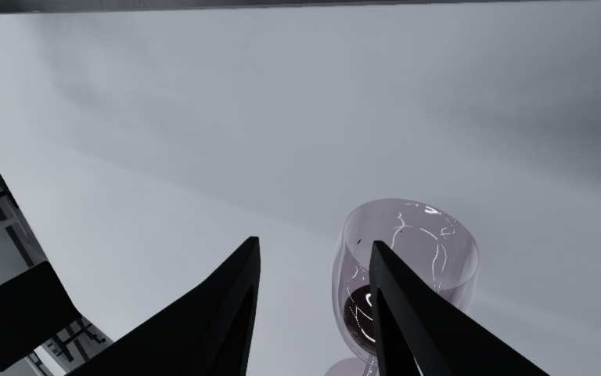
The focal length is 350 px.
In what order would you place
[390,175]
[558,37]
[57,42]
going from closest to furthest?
[558,37]
[390,175]
[57,42]

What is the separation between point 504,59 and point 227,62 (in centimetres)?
18.5

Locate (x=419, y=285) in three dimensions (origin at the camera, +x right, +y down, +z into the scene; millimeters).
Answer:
(28, 23, 82)

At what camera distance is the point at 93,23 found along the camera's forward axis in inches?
13.56

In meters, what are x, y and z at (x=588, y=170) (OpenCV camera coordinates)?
(0.136, -0.008, 0.167)

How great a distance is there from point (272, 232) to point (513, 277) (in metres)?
0.195

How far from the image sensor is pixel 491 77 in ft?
0.567

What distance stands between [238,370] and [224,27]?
23.1 cm

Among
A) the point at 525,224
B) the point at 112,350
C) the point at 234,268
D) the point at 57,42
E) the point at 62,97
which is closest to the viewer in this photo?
the point at 112,350

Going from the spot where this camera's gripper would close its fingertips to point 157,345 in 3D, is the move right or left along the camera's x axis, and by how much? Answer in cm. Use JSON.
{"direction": "left", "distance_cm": 2.9}

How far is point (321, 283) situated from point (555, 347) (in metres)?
0.175

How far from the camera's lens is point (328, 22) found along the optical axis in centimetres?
20.8

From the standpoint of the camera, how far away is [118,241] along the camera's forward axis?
589mm

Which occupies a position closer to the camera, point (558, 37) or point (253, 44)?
point (558, 37)

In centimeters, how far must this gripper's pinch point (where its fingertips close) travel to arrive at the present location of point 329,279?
20.8

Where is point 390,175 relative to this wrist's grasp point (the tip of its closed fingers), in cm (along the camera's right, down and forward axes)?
(5.3, -3.0, 11.3)

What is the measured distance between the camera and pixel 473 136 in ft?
0.624

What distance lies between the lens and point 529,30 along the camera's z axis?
0.156 metres

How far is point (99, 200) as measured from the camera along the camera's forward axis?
1.809 ft

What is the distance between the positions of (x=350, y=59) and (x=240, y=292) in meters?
0.165

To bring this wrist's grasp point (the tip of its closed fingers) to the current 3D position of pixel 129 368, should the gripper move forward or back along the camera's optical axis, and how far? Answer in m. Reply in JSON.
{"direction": "back", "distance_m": 0.064}

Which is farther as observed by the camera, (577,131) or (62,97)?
(62,97)

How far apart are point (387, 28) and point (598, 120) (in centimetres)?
10.7

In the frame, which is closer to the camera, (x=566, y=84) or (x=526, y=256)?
(x=566, y=84)

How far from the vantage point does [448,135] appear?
198mm

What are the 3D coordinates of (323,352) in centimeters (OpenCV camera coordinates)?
(2.5, 17.6, 37.8)

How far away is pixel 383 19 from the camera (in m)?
0.189
